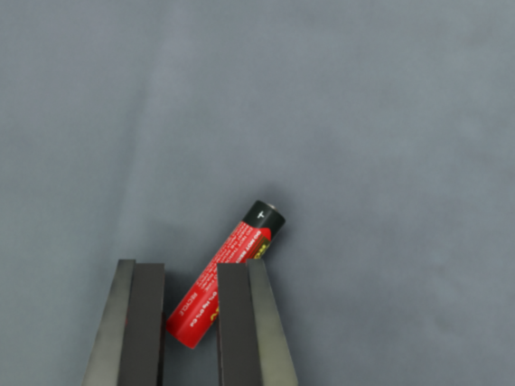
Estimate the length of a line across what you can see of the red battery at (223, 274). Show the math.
Physical span ~ 4.3 cm
Edge pixels: (177, 339), (273, 207)
Span in the image = sqrt((273 - 177)**2 + (339 - 207)**2) = 163 px
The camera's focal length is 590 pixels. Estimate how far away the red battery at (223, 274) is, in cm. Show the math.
Depth = focal length * physical span / span in the image = 590 * 4.3 / 163 = 15.6 cm
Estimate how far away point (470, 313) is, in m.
0.17
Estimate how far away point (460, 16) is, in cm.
18.8
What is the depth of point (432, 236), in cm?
17.3
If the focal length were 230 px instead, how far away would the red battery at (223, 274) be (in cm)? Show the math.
Depth = focal length * physical span / span in the image = 230 * 4.3 / 163 = 6.1 cm
